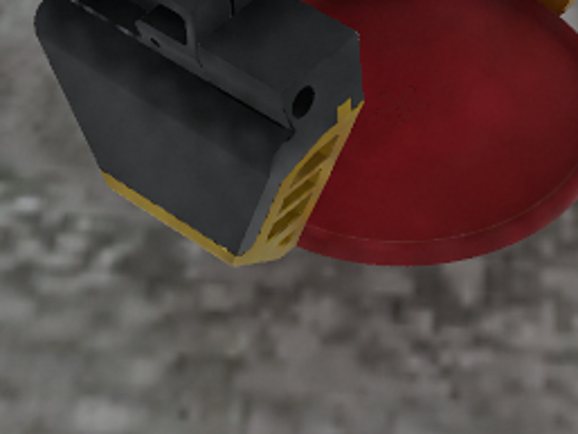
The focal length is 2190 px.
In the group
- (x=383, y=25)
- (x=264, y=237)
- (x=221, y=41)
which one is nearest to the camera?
(x=221, y=41)

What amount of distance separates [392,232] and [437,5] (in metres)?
0.069

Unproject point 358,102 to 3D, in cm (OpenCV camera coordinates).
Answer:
(1.2, -2.0, 39.2)

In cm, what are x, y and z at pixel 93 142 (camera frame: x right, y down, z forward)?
(-3.7, -1.4, 41.9)

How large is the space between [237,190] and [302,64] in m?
0.028

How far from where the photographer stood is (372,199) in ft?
1.476

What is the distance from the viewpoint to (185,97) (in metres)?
0.389

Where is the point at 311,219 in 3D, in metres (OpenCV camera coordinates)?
(0.005, 0.000, 0.446)

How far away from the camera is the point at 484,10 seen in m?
0.488

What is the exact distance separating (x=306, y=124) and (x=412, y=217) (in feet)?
0.228

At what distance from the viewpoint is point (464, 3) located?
0.490 m

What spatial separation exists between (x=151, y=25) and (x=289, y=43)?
2.6 centimetres

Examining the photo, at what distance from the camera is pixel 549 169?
0.454m

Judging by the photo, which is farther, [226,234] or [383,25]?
[383,25]

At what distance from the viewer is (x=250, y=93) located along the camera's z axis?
0.379 metres

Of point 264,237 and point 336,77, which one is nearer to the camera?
point 336,77

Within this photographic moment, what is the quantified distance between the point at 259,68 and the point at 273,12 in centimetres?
1.5

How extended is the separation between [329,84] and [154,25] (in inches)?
1.31

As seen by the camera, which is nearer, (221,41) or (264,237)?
(221,41)

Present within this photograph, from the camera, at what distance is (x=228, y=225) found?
40.2cm

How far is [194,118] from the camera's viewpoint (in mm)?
387

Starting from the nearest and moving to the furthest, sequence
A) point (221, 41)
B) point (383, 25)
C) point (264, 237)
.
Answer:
1. point (221, 41)
2. point (264, 237)
3. point (383, 25)

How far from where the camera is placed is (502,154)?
0.458 m
